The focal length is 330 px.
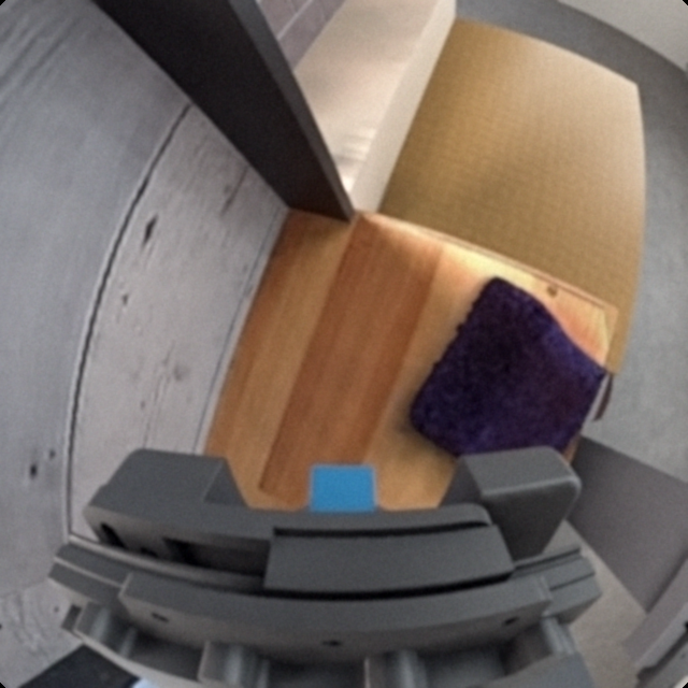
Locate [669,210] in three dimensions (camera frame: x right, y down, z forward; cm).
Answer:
(120.8, -49.7, 73.8)

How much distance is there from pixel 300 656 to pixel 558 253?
1.650ft

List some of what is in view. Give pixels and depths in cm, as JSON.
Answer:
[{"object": "folded purple cloth", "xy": [496, 366], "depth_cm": 18.0}]

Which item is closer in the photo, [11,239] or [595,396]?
[11,239]

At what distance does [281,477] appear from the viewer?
0.21 metres

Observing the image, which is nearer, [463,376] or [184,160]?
[184,160]

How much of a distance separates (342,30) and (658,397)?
1.29 meters

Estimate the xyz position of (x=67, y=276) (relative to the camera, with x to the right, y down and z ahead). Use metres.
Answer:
(-0.098, -0.024, 0.088)

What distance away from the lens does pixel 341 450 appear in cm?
20.8

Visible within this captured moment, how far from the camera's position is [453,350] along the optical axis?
184 millimetres

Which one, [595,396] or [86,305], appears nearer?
[86,305]

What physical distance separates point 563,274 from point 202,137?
0.46m

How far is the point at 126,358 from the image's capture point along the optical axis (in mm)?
130

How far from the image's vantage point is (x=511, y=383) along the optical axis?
0.581 feet

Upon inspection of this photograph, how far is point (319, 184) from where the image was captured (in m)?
0.16

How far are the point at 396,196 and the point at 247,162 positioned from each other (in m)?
0.33

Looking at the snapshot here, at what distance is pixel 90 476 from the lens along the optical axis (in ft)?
0.40

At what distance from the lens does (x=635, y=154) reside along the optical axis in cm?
35.5
